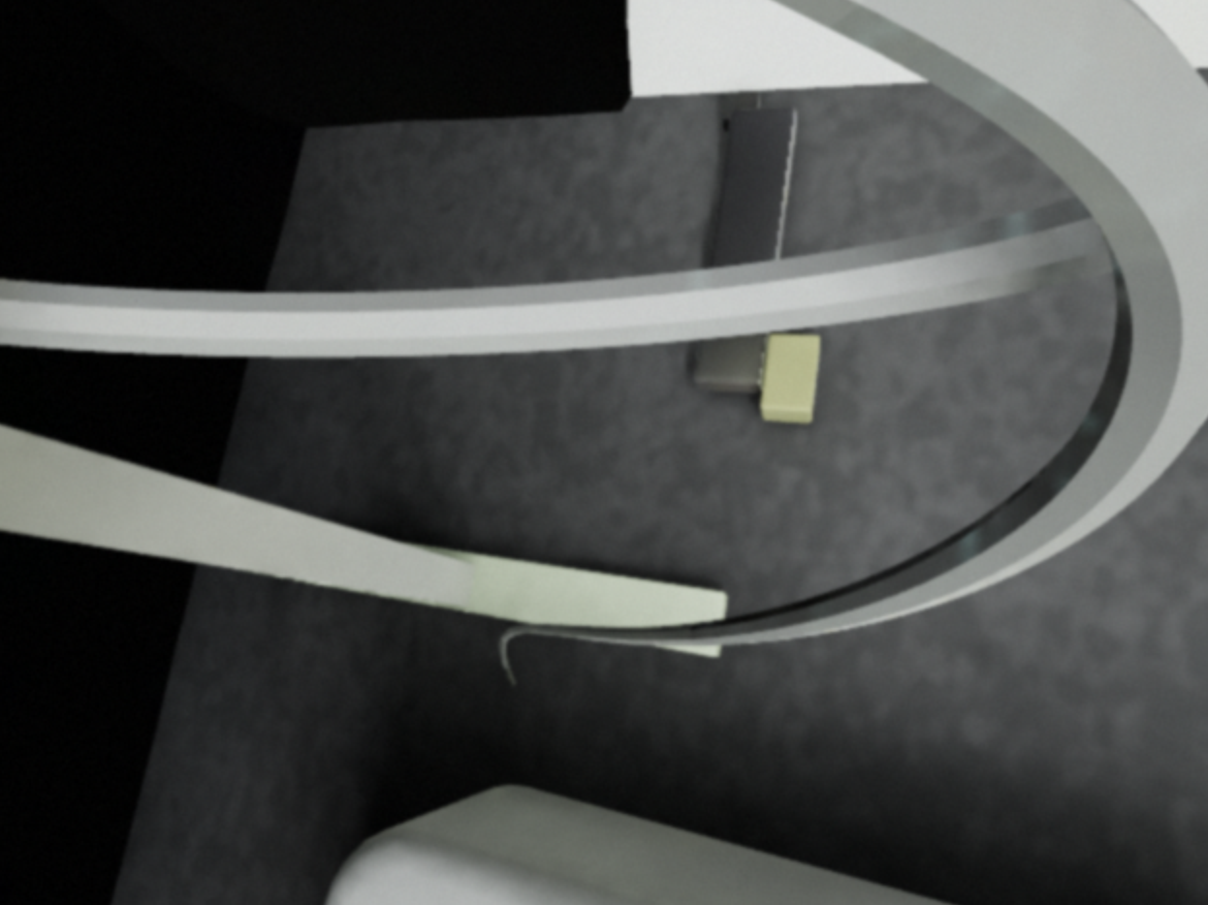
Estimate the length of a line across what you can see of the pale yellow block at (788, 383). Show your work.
True size ≈ 9.3 cm
Endpoints: (784, 422), (795, 335)
Apparent size = √((795 − 784)² + (422 − 335)²) = 88 px
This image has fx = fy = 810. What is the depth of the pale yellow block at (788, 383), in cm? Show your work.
Depth = focal length × true size / apparent size = 810 × 9.3 / 88 = 85.6 cm
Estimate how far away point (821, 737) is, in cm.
82.1
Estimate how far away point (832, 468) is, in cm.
86.9
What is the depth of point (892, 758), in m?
0.796
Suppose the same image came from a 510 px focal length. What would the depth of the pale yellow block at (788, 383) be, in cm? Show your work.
Depth = focal length × true size / apparent size = 510 × 9.3 / 88 = 53.9 cm
